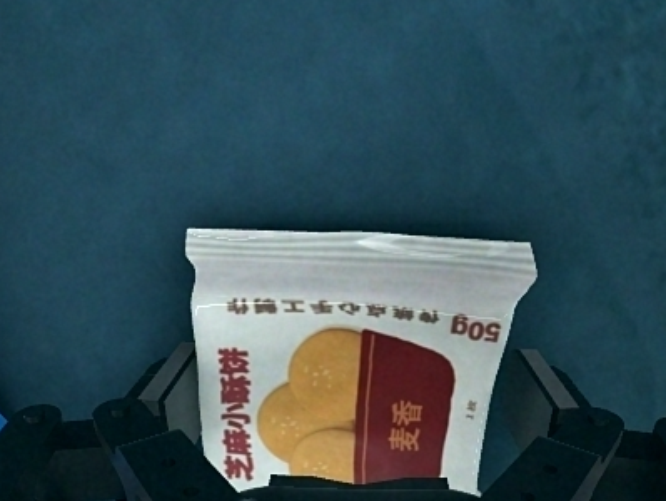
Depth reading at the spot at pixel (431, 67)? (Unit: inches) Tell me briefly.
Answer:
Estimated at 5.5 in.
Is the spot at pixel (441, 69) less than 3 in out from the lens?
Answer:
no
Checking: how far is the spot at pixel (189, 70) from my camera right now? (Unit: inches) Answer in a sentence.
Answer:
The depth is 5.6 in.
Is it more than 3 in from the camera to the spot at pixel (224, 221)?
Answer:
yes
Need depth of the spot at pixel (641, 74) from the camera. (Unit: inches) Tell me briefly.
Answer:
Close to 5.4 in.
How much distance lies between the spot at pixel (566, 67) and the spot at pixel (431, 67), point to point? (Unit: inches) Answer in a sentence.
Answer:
I'd say 1.6 in.
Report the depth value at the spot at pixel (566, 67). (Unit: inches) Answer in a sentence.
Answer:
It's 5.5 in away.
